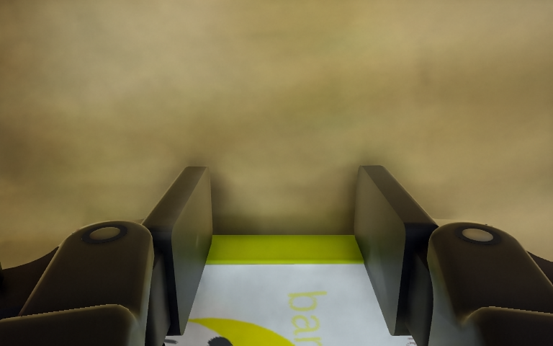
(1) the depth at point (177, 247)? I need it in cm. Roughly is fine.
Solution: Roughly 6 cm
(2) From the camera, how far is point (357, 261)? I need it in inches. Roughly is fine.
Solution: Roughly 4 in
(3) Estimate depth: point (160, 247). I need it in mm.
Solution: Roughly 61 mm
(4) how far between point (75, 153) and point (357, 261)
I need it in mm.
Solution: Roughly 77 mm
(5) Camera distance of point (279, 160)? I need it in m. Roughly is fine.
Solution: Roughly 0.10 m
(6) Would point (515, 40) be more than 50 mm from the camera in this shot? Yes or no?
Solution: Yes
